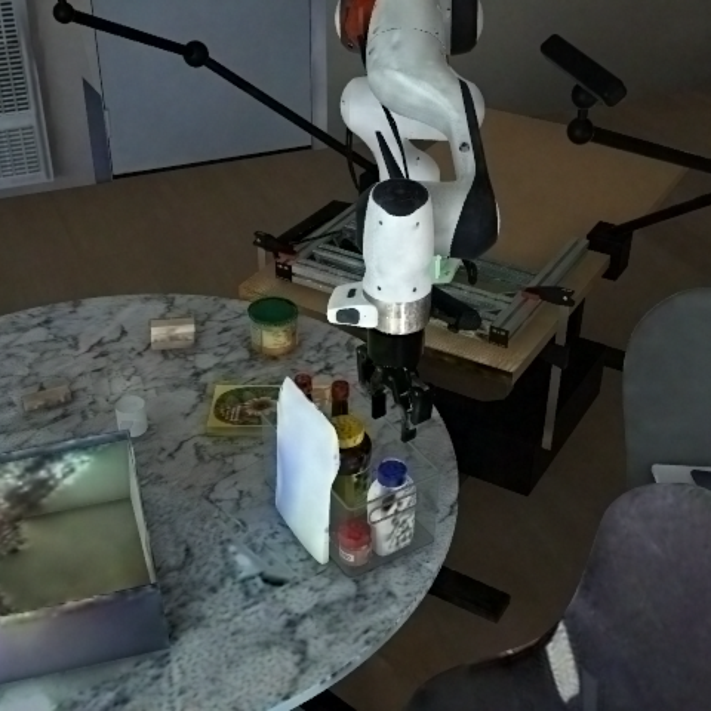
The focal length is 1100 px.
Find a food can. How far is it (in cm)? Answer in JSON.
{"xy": [280, 307], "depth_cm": 194.2}
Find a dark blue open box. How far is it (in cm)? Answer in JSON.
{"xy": [76, 511], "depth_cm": 158.1}
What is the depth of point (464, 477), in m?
2.695
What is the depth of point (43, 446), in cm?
151.8
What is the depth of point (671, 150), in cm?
164.7
